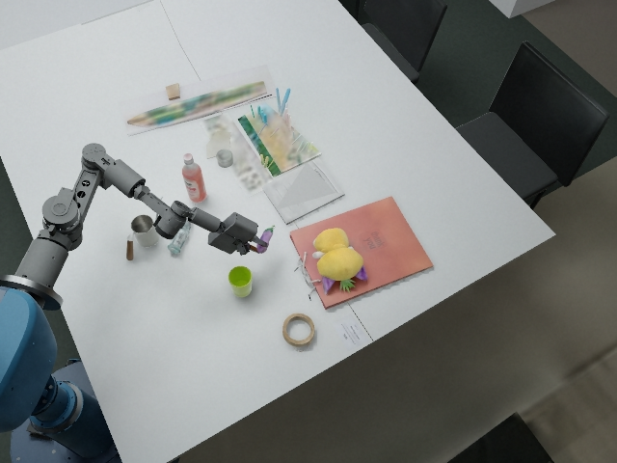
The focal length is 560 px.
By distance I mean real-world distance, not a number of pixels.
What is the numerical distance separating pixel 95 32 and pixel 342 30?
1057 millimetres

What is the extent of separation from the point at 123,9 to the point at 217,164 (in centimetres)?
97.1

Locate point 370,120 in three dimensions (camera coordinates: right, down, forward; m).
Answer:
(0.242, -0.433, 2.168)

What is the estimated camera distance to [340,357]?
1.687 m

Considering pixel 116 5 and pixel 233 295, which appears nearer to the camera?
pixel 233 295

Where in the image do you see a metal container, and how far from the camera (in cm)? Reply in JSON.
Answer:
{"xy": [145, 235], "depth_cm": 179.7}

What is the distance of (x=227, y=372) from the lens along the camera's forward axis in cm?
165.4

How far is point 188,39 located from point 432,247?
1363 mm

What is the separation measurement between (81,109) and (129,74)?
245mm

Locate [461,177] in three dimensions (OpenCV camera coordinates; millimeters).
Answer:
(559, -196, 2039)

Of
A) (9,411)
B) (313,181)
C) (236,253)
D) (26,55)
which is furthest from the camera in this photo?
(26,55)

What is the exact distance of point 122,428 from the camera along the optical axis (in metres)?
1.567

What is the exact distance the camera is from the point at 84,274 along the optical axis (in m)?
1.804

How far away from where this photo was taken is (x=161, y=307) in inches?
69.05

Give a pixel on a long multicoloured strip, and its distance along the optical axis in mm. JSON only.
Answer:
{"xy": [139, 109], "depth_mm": 2162}

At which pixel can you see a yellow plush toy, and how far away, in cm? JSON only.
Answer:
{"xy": [335, 261], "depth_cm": 175.3}

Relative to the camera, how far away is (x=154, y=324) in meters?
1.724

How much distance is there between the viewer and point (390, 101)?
7.282ft

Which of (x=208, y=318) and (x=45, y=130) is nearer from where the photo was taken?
(x=208, y=318)

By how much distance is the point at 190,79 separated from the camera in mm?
2253
